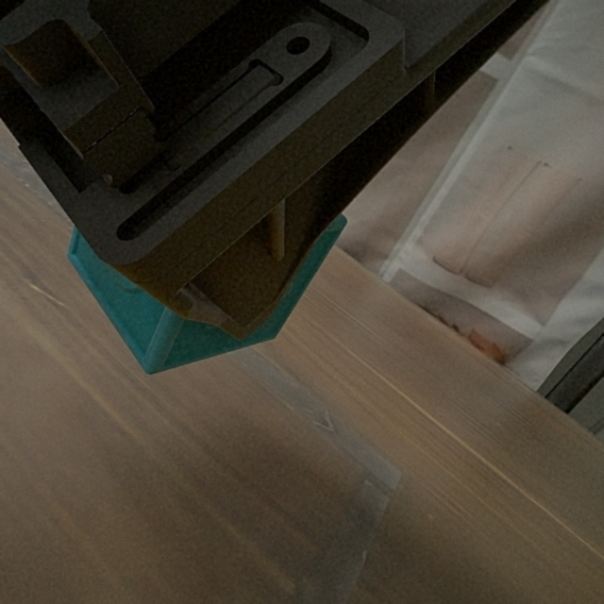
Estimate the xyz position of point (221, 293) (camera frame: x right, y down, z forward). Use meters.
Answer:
(-0.019, -0.002, 0.106)

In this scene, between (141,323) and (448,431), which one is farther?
(448,431)

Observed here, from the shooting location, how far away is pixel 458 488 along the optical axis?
27.0cm

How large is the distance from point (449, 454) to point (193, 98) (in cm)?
28.7

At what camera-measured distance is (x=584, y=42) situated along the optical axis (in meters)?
0.387

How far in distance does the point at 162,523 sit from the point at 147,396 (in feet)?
0.204

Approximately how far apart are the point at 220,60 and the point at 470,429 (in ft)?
1.066

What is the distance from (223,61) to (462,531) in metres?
0.260

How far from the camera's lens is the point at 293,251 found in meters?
0.116

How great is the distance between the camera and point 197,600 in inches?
6.10

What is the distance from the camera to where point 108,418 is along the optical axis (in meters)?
0.194

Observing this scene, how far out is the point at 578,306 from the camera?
0.438 metres

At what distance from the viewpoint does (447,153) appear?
453 mm

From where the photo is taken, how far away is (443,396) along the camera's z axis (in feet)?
1.145

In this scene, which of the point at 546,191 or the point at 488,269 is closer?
the point at 546,191

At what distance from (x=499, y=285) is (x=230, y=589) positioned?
0.398 metres

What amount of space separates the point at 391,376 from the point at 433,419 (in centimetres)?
4.3

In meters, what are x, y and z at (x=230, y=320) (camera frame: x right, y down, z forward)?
(-0.019, 0.005, 0.117)

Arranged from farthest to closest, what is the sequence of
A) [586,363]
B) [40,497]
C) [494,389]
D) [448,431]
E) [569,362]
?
[569,362] > [586,363] > [494,389] > [448,431] > [40,497]

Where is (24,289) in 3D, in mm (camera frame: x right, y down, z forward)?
(-145, -7, 230)

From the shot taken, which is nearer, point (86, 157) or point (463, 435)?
point (86, 157)

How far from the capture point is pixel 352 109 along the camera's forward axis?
0.199ft

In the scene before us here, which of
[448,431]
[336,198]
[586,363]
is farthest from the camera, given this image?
[586,363]
